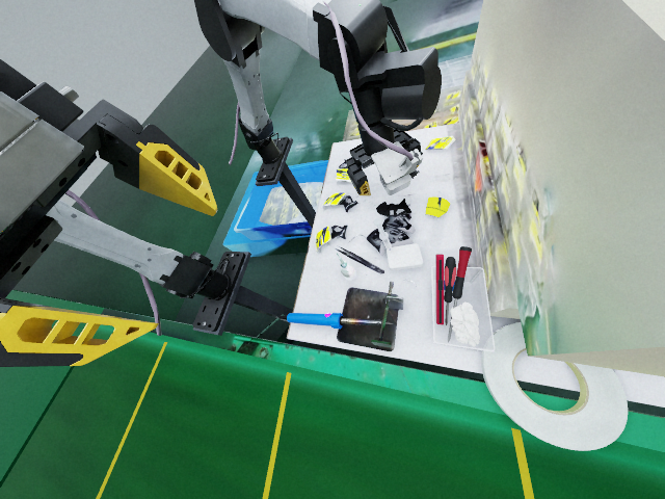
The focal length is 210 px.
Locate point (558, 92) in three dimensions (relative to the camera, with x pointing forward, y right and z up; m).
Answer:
(0.194, 0.207, 0.144)

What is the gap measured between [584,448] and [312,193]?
4.443 feet

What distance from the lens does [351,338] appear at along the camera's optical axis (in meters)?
0.40

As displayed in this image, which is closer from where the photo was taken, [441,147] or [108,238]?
[108,238]

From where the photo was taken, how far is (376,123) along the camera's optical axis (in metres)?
0.35

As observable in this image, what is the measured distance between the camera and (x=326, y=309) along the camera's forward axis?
17.54 inches

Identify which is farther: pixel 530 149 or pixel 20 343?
pixel 530 149

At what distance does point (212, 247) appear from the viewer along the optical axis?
178.0 cm

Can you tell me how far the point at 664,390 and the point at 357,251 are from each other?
1.493 feet

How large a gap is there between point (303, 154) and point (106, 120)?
2.04 m

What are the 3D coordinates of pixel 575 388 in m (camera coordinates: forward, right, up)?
(0.289, 0.331, -0.189)

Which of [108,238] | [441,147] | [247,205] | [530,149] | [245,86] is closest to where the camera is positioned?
[530,149]

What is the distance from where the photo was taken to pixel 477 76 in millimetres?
439

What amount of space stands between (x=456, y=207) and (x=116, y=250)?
2.064 feet

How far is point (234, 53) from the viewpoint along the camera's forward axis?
37.0cm

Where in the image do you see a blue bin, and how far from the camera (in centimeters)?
(249, 230), 125.9 centimeters

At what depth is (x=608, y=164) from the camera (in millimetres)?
144

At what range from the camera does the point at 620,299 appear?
0.13 m

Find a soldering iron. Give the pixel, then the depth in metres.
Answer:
(308, 318), 0.422 metres
